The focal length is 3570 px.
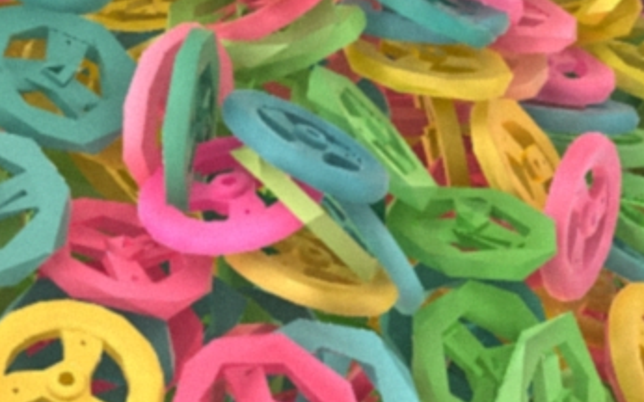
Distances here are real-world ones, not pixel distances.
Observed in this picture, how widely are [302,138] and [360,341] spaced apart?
3.6 cm

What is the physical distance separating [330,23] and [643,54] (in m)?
0.10

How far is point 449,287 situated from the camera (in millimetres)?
614

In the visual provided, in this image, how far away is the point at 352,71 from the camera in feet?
2.07

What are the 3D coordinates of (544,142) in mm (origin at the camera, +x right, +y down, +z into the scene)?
(40, -11, 647)

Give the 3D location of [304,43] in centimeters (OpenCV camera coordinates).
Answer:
(-0.3, -2.7, 60.5)

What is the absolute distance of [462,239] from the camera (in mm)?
608

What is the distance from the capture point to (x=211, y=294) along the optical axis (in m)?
0.59

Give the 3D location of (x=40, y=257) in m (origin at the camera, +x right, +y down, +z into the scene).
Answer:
(-0.044, 0.009, 0.563)

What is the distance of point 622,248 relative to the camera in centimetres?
65.8

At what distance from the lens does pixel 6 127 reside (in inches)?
22.82

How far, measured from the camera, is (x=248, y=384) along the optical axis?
0.56 m

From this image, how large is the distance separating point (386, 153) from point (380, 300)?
0.132 ft

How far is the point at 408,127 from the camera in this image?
649 millimetres

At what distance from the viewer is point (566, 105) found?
0.66 metres
